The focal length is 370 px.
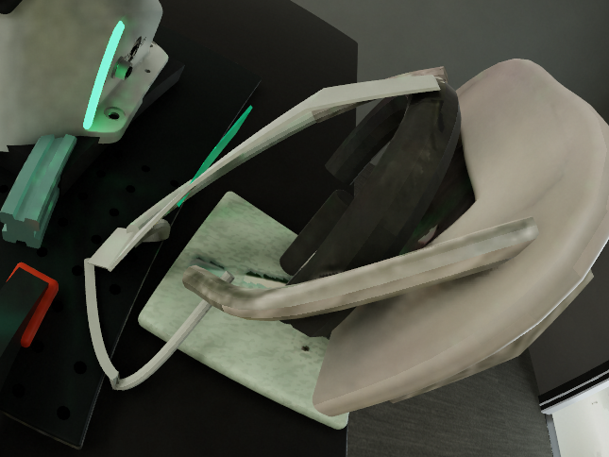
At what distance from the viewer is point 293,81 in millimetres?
546

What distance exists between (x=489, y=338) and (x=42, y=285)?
7.79 inches

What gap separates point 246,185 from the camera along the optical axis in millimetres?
335

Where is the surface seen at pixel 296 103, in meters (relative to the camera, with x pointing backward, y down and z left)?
(-0.500, -0.174, 0.014)

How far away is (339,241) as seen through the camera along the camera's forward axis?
12.9 cm

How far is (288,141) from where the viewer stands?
42.3cm

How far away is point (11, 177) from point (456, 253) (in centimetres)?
25.8

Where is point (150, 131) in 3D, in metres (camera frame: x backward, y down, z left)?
(-0.290, -0.082, 0.130)

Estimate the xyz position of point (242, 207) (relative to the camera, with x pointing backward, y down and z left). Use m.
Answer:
(-0.293, -0.017, 0.049)

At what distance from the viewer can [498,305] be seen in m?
0.090

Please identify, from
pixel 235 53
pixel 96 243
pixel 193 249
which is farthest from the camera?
pixel 235 53

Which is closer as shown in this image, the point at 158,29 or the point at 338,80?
the point at 158,29

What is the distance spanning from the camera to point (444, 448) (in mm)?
1315

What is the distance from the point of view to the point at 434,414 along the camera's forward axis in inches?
55.77

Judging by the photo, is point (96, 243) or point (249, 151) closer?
point (96, 243)

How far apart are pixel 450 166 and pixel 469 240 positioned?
133 millimetres

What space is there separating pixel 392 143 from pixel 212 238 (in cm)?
15.9

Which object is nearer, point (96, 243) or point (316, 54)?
point (96, 243)

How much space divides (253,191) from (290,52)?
0.413 m

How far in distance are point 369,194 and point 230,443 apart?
15.7 centimetres

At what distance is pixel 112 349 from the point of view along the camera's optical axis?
0.565 ft

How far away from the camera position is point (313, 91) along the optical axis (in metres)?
0.565

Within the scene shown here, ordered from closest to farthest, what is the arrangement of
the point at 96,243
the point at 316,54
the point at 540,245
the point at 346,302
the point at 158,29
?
the point at 540,245, the point at 346,302, the point at 96,243, the point at 158,29, the point at 316,54
